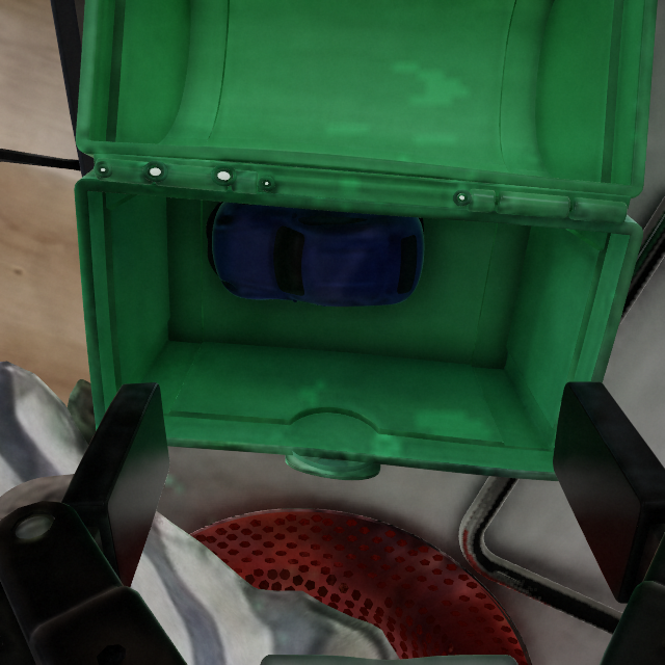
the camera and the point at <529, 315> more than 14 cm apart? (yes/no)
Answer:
yes
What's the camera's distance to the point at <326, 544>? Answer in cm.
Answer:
approx. 29.1 cm
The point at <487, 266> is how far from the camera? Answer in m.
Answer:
approx. 0.232 m
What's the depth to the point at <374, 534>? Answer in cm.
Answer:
approx. 28.5 cm
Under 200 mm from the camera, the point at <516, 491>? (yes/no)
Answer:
no
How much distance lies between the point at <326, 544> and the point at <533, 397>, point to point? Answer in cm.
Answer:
approx. 11.8 cm
